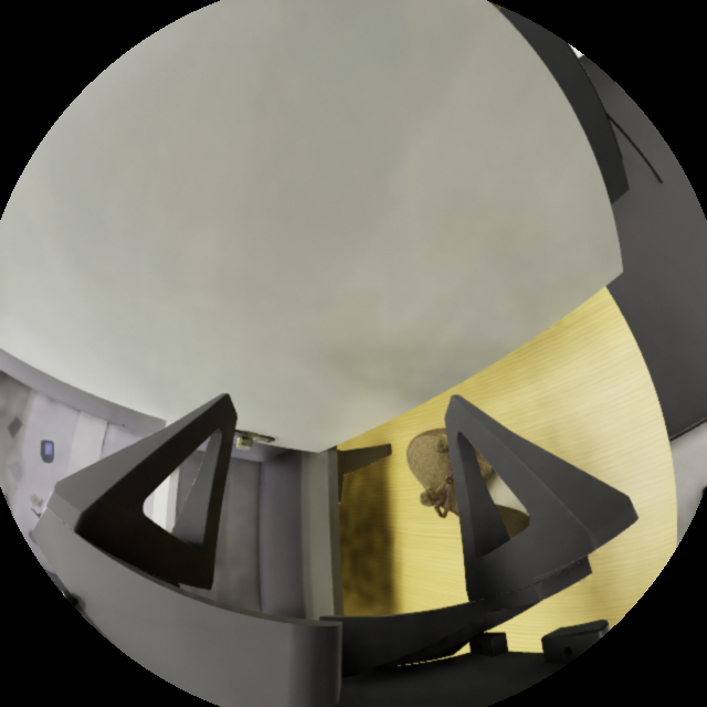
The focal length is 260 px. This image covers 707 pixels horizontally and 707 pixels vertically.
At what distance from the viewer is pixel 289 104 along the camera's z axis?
0.05m

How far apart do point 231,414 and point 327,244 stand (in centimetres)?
7.7

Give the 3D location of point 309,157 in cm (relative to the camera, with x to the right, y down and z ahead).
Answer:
(-1.3, -5.8, 6.1)

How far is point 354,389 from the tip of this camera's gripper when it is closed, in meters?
0.08

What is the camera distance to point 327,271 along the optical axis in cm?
9.9

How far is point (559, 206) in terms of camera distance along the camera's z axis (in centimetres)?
7.0

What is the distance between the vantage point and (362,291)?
0.11m

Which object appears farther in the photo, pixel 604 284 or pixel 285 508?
pixel 285 508

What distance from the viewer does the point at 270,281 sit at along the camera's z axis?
10.0 centimetres

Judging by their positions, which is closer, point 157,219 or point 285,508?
point 157,219

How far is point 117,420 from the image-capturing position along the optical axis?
1.081 ft

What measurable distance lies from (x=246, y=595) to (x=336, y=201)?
646 mm

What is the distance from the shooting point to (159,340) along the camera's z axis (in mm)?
123

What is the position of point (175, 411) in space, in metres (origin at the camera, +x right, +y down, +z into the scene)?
(-0.173, 0.056, 0.207)

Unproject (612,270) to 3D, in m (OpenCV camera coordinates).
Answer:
(0.151, -0.049, 0.092)

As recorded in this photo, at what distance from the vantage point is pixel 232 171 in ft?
0.20

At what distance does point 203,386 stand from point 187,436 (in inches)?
4.60

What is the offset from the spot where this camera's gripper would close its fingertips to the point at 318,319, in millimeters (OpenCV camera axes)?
(-10, -37, 21)

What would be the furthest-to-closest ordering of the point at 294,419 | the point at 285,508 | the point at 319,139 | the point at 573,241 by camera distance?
the point at 285,508 → the point at 294,419 → the point at 573,241 → the point at 319,139

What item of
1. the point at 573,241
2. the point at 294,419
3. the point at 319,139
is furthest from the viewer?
the point at 294,419

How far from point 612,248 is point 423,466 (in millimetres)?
277

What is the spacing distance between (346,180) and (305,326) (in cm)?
7.2

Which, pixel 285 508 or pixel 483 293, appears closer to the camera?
pixel 483 293

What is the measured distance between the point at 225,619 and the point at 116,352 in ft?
0.61

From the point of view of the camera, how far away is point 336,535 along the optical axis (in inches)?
10.25

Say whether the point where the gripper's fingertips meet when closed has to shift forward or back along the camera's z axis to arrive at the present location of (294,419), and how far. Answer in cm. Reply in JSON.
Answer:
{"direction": "forward", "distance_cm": 12.2}

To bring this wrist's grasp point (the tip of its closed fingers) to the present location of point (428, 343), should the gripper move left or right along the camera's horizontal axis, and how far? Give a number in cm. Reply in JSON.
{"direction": "right", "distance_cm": 4.8}
